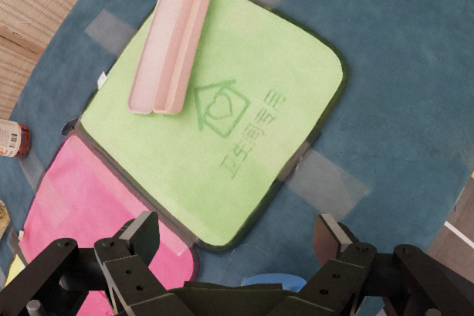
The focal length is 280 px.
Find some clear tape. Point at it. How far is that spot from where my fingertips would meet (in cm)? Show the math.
Where the fingertips would meet: pixel (236, 227), depth: about 14.5 cm
Clear tape: pixel (330, 184), depth: about 29.9 cm
Forward = object depth - fingertip depth = 29.9 - 14.5 = 15.4 cm
Right of the fingertips: about 9.8 cm
Down from the fingertips: about 0.7 cm
Distance = sqrt(forward^2 + right^2 + down^2) = sqrt(15.4^2 + 9.8^2 + 0.7^2) = 18.3 cm
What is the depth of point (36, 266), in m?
0.068
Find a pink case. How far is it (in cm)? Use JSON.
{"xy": [170, 12], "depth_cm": 36.9}
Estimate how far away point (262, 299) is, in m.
0.070
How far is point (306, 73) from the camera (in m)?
0.321
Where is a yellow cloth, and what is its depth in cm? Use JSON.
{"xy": [16, 268], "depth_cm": 37.2}
